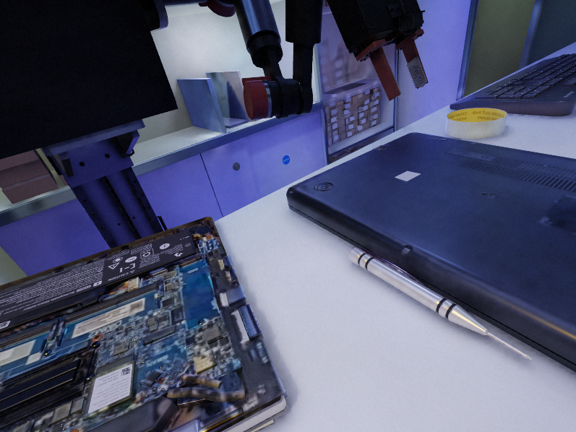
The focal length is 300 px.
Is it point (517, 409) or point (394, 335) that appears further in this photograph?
point (394, 335)

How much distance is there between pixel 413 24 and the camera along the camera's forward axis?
414mm

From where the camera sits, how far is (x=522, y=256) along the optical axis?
18.6cm

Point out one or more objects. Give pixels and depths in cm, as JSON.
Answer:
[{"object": "tape roll", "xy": [482, 127], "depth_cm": 42.3}, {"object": "silver precision screwdriver", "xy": [403, 280], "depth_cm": 20.6}, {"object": "blue upright panel", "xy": [194, 100], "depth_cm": 154.1}, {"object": "black keyboard", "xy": [571, 89], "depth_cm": 47.9}]

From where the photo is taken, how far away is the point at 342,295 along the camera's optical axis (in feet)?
0.726

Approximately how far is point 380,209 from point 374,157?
0.129 meters

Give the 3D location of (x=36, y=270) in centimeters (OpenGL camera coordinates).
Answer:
(-90.6, -21.2, -114.7)

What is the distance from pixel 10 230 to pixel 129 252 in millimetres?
1087

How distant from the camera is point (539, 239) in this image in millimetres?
196

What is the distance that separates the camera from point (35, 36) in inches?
18.04

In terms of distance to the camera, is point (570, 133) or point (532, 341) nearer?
point (532, 341)

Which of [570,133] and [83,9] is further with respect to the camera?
[83,9]

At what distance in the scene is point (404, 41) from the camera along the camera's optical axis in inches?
18.92

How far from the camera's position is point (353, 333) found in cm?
19.0

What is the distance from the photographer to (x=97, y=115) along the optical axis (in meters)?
0.524

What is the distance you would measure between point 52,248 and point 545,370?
1422 millimetres

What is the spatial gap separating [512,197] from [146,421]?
0.309 m

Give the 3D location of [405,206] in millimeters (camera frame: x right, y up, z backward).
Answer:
(110, 6, -264)
